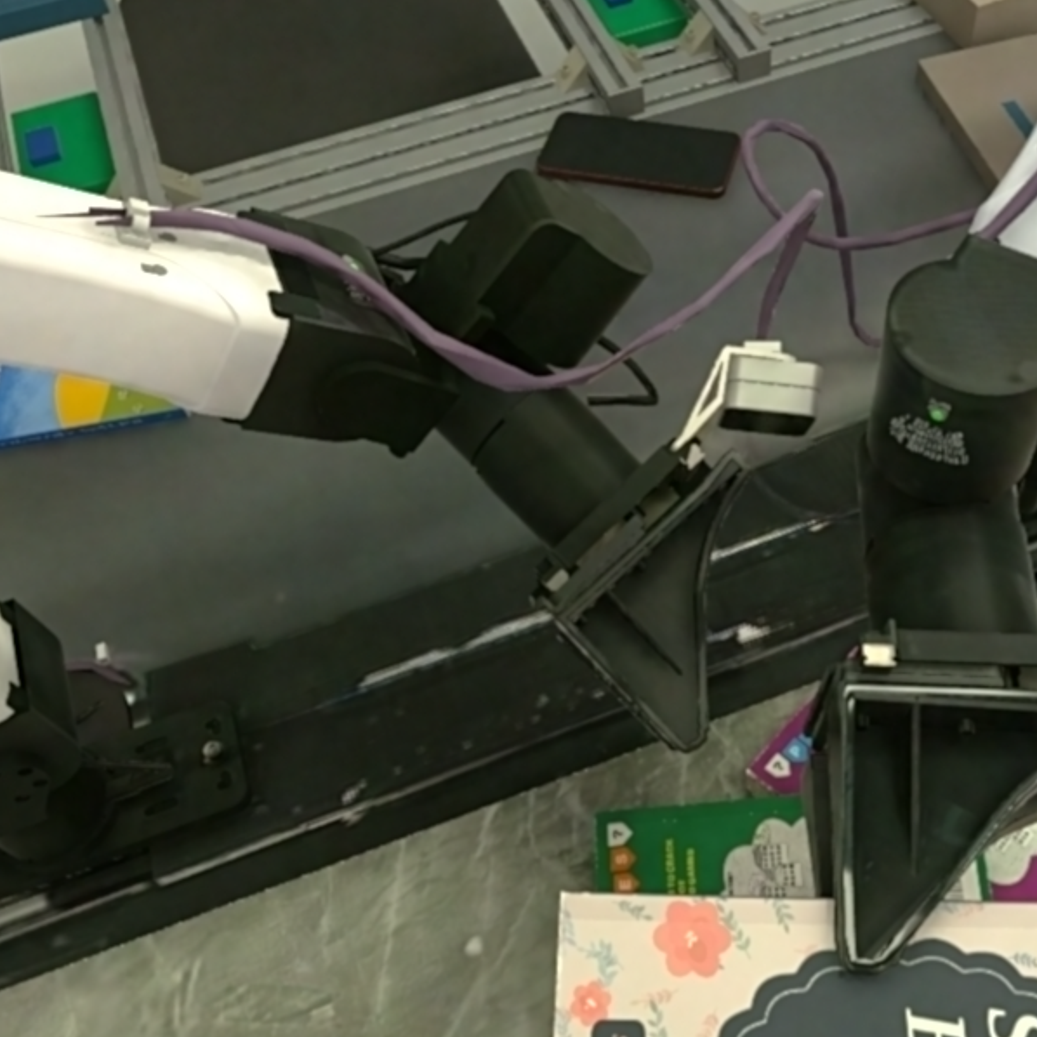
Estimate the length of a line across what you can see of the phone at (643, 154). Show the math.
Physical span ≈ 15.6 cm
Endpoints: (545, 141), (734, 167)
Span in the image = √((734 - 545)² + (167 - 141)²) = 191 px
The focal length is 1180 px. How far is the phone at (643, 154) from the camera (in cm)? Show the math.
Distance = focal length × physical span / span in the image = 1180 × 15.6 / 191 = 96.4 cm
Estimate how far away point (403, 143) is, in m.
0.97
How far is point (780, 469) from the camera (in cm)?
77.4
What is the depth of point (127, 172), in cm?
92.2
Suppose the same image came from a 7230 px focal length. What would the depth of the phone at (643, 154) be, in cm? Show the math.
Distance = focal length × physical span / span in the image = 7230 × 15.6 / 191 = 590.5 cm
